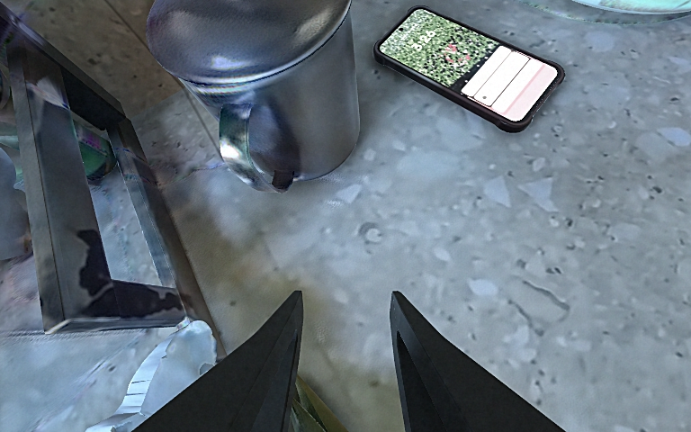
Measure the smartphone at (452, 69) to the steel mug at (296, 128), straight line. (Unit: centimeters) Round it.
The distance separating the smartphone at (452, 69) and the steel mug at (296, 128) is roughly 18 cm.
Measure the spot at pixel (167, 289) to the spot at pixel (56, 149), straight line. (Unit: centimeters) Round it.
The distance separating the spot at pixel (167, 289) and the spot at pixel (56, 149) is roughly 11 cm.
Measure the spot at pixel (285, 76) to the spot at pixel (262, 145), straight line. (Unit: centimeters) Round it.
The distance separating the spot at pixel (285, 76) and the spot at pixel (262, 145) is roughly 6 cm.
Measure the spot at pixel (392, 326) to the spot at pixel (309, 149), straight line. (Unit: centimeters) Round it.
The distance separating the spot at pixel (392, 326) and the spot at pixel (309, 149) is roughly 14 cm.
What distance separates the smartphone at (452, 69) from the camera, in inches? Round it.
The smartphone at (452, 69) has a depth from the camera of 10 in.
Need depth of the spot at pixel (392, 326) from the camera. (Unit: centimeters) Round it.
Seen from the camera, the spot at pixel (392, 326) lies at a depth of 10 cm.
